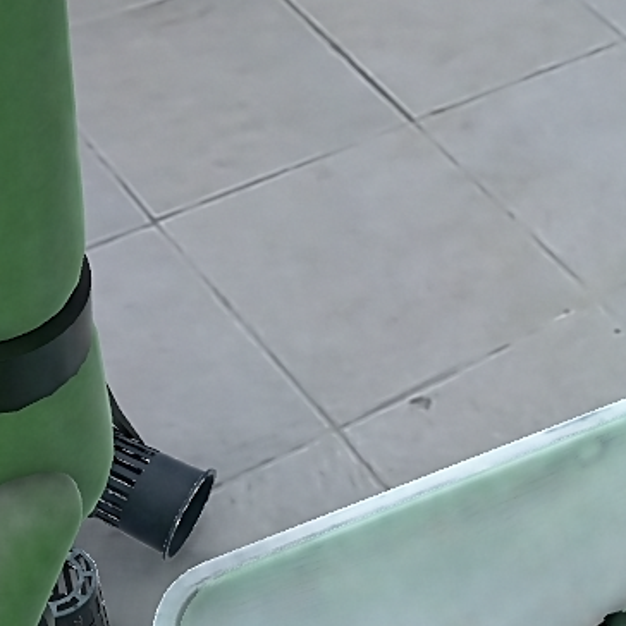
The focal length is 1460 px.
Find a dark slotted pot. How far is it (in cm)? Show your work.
Position in the image: (157, 518)
Opposite edges: (133, 537), (166, 454)
Apparent size = sqrt((166 - 133)**2 + (537 - 454)**2) = 89 px
Actual size ~ 6.7 cm
Distance = focal length * actual size / apparent size = 1460 * 6.7 / 89 = 109.9 cm
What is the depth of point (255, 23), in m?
1.589
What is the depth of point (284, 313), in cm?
132.5
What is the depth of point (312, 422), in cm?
125.0
